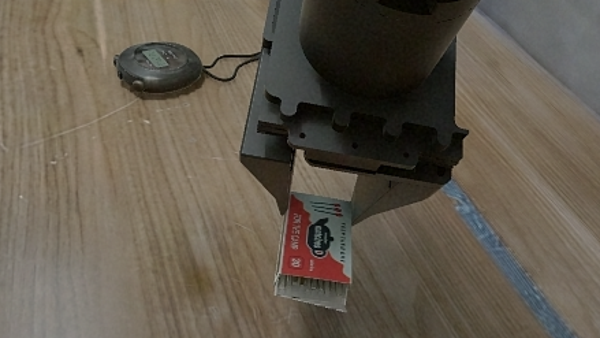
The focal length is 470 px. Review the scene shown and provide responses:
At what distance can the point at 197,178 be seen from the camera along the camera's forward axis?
1.144 ft

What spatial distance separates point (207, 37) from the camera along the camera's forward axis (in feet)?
1.608

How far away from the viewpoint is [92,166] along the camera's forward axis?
13.40 inches

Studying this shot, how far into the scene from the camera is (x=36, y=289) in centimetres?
27.0

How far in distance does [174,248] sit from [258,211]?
0.208 feet

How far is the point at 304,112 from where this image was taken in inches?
6.95

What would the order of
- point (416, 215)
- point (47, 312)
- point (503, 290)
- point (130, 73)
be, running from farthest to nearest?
point (130, 73), point (416, 215), point (503, 290), point (47, 312)

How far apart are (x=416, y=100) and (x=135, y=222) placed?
211 mm

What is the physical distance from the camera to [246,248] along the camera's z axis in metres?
0.312

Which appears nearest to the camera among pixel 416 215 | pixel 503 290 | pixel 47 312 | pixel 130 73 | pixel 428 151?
pixel 428 151

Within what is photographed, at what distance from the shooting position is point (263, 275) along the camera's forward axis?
29.9 cm

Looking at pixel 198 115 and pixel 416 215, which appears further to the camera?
pixel 198 115

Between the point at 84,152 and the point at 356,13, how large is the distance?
0.273 m

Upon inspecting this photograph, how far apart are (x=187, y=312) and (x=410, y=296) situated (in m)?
0.141

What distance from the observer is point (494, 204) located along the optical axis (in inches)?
15.12

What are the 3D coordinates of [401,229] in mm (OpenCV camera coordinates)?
(77, 45, 347)

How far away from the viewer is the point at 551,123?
49.4 centimetres

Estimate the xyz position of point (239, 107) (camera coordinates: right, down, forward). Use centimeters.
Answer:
(-5.1, -5.4, 41.7)

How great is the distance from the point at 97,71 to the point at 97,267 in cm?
20.1

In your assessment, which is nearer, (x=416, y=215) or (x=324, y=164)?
(x=324, y=164)

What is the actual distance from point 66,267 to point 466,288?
0.255m

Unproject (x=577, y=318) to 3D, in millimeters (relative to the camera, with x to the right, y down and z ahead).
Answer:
(196, 105, 314)
